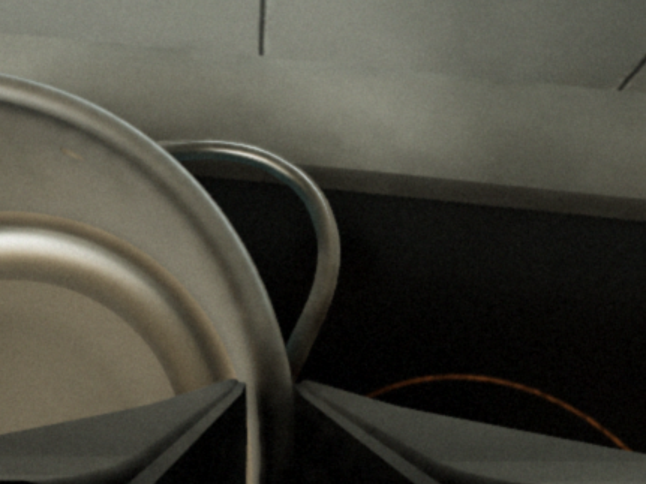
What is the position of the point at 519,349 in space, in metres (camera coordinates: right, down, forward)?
(0.043, 0.024, 0.143)

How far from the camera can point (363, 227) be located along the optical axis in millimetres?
152

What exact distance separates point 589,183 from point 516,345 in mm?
51

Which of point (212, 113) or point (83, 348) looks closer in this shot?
point (83, 348)

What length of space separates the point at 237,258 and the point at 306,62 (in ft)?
0.329

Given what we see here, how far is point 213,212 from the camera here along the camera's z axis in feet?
0.299

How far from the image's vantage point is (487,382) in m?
0.140

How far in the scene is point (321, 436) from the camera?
52 millimetres

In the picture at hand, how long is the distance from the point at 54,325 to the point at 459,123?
11.3cm

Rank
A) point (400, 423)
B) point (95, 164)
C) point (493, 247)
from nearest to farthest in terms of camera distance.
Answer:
point (400, 423)
point (95, 164)
point (493, 247)

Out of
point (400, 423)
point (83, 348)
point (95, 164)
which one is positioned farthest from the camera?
point (83, 348)

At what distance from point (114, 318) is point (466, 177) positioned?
93 mm

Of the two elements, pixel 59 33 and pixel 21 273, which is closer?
pixel 21 273

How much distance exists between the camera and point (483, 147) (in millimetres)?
168

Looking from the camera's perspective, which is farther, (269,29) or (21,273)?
(269,29)

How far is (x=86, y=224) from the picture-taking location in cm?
13.4

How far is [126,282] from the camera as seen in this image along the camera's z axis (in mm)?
138

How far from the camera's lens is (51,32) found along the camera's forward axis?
0.167 metres

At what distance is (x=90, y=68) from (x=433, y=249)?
0.339 ft

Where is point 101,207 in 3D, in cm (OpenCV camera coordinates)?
(-4.5, -0.7, 12.3)

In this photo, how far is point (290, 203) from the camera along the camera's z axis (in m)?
0.152

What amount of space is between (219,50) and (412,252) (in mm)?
77

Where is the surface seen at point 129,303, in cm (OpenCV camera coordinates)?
(-4.3, 1.4, 13.7)
